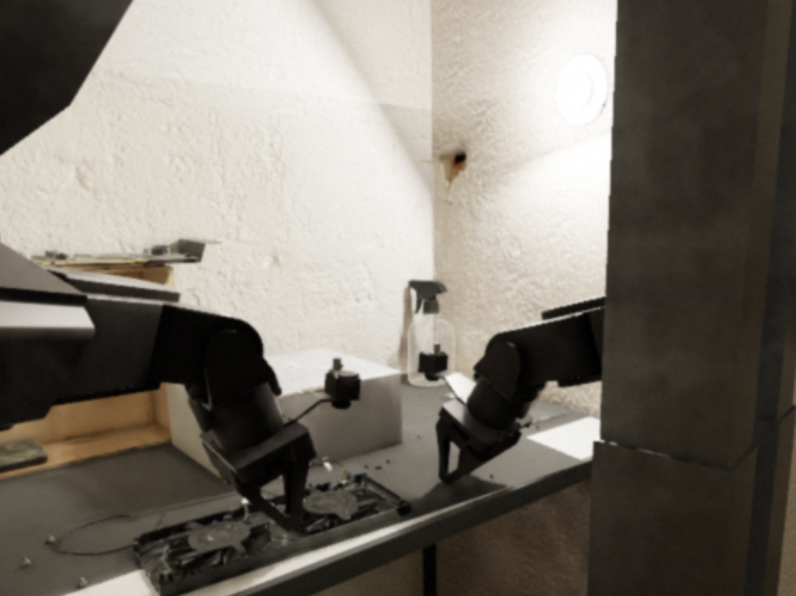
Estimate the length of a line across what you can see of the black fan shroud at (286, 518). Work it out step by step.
True size: about 24.6 cm
Endpoints: (142, 567), (384, 486)
Apparent size = sqrt((384 - 142)^2 + (567 - 486)^2) = 255 px
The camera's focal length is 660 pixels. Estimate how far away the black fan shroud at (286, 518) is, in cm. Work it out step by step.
Distance = focal length * true size / apparent size = 660 * 24.6 / 255 = 63.7 cm
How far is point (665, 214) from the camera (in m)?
0.32
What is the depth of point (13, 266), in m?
0.33
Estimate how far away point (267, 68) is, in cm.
96.0
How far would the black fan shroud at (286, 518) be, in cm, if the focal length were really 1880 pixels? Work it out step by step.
Distance = focal length * true size / apparent size = 1880 * 24.6 / 255 = 181.4 cm
